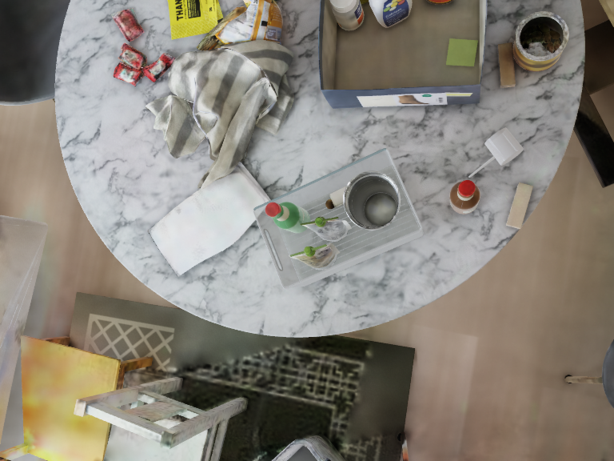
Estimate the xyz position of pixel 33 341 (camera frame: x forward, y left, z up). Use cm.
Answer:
(189.2, 81.3, -32.9)

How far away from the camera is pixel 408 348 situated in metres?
1.858

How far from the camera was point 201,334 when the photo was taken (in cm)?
200.8

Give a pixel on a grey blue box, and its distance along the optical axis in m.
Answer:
(384, 63), 1.187 m

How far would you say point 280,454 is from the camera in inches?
64.64

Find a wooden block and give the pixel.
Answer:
(520, 201)

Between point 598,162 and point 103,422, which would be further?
point 103,422

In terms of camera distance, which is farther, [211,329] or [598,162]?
[211,329]

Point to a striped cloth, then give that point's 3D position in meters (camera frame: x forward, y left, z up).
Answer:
(229, 124), at (1.210, 0.148, 0.201)

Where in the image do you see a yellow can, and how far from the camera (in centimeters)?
(544, 38), 110.8 centimeters

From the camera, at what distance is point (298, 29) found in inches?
48.60

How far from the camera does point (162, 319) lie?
2.043 metres

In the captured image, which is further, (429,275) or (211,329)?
(211,329)

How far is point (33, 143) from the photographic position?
221.6 cm

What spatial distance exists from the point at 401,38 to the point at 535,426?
1167 millimetres

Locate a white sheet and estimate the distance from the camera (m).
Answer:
(194, 217), 1.235 m

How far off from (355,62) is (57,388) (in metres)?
1.308

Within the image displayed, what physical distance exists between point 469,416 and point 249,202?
39.85 inches

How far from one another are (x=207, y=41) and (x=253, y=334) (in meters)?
1.003

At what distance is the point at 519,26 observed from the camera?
108.0cm

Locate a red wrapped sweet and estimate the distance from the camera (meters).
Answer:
[136, 56], 1.300 meters

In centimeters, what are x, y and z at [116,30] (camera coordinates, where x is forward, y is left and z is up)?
(132.7, 39.7, 41.6)

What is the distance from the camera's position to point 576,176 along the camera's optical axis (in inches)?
70.81
